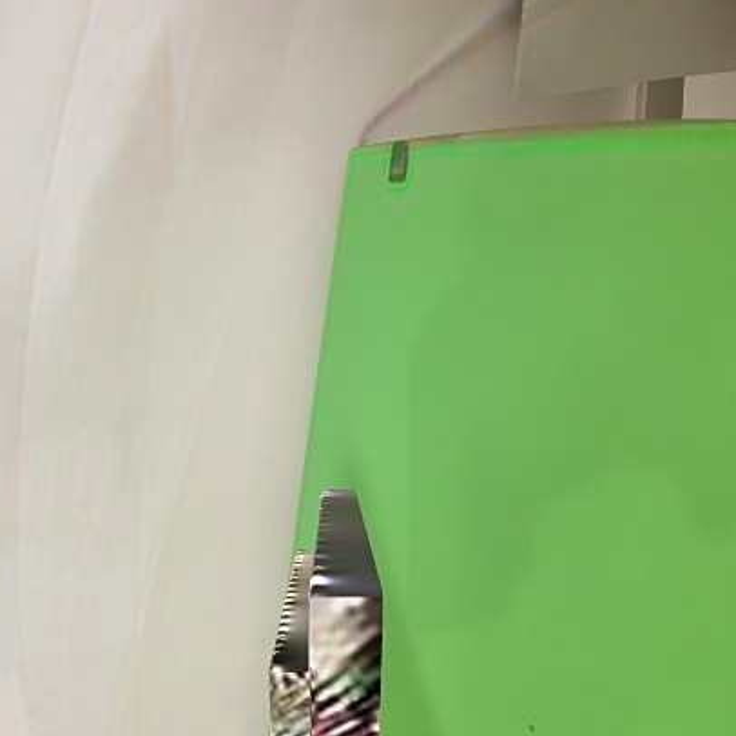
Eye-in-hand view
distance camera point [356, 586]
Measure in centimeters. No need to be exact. Around 7 centimeters
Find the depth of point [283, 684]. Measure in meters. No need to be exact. Around 0.07 meters
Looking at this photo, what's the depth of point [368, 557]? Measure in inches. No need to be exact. Around 3 inches
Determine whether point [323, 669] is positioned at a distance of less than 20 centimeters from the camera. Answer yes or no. Yes
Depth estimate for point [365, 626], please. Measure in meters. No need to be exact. Around 0.06 meters
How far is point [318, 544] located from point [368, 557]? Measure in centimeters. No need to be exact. Around 1 centimeter
